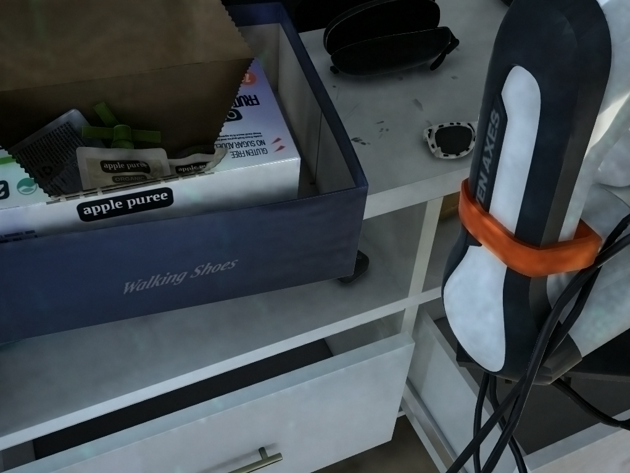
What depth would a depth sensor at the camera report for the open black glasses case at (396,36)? I'd estimate 79.2 cm.
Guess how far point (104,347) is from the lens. It's roughly 77.2 cm from the lens.
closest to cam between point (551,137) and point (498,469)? That would be point (551,137).
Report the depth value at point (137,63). 55.8 cm or so.
